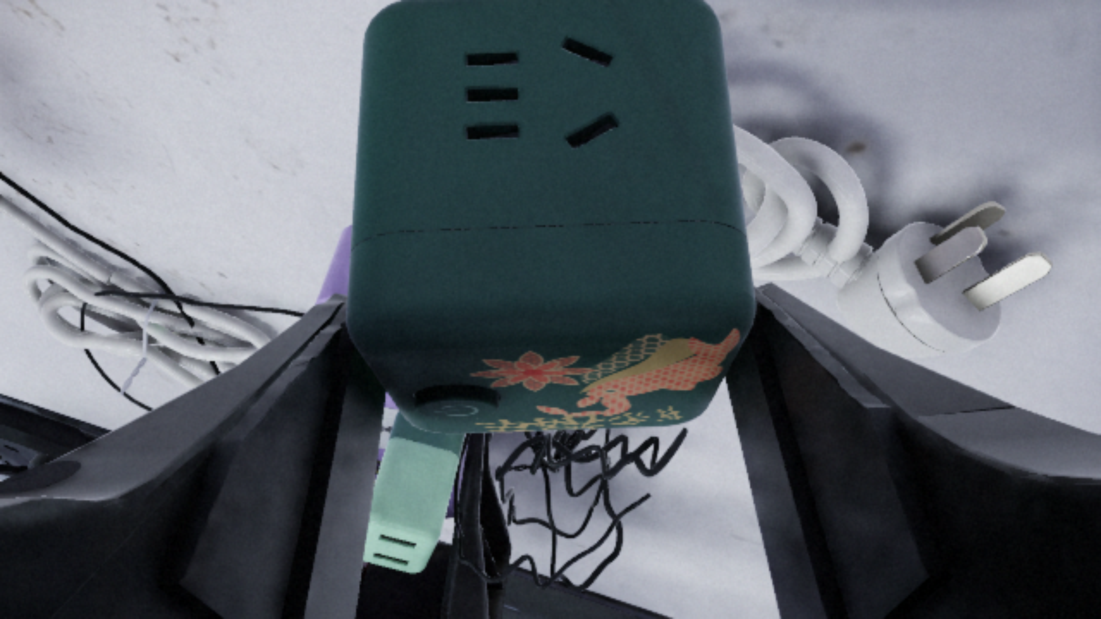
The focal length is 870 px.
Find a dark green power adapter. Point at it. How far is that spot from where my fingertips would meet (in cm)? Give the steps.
Where the fingertips would meet: pixel (552, 287), depth ≈ 14.6 cm
Dark green power adapter: pixel (587, 232), depth ≈ 11.7 cm
Forward = object depth − fingertip depth = 11.7 − 14.6 = -2.9 cm
Right of the fingertips ≈ 0.5 cm
Down from the fingertips ≈ -0.7 cm
Distance = √(forward² + right² + down²) = √((-2.9)² + 0.5² + (-0.7)²) = 3.0 cm
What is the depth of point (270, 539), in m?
0.101
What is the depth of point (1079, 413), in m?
0.251
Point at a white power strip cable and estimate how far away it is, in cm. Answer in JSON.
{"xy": [50, 241], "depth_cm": 41.7}
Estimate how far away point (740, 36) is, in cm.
20.4
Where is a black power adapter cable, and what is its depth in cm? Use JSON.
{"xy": [188, 301], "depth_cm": 39.6}
